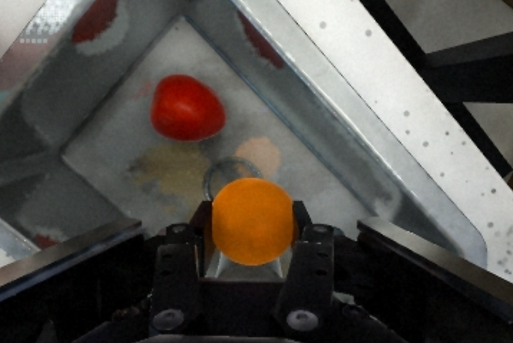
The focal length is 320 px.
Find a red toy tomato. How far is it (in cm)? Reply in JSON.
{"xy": [176, 104], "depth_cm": 18.1}
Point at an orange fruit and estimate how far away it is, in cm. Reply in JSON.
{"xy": [262, 205], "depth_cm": 13.7}
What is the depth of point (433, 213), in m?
0.167
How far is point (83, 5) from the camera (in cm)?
14.0
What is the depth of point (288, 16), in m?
0.143
